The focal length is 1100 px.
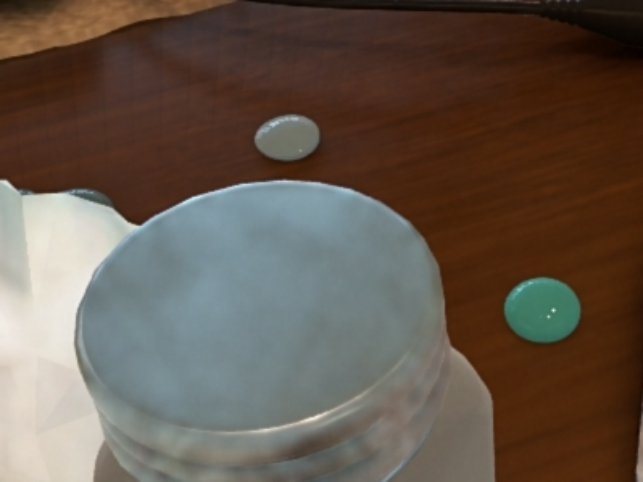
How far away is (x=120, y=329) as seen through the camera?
0.430 feet

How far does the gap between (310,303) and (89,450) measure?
12.9cm

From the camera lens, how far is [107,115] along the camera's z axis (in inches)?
13.94

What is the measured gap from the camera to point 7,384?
0.833ft

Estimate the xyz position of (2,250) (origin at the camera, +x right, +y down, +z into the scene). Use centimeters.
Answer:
(-6.8, 0.2, 25.0)

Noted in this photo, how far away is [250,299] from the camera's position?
13.2 cm

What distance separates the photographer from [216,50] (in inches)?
14.75

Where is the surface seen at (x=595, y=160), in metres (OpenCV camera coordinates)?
(0.079, -0.024, 0.312)

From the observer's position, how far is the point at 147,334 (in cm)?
13.0

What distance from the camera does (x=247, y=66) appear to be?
14.40 inches

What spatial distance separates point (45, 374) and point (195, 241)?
0.12 m

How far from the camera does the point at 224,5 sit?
0.40m

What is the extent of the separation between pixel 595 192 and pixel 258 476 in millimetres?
203
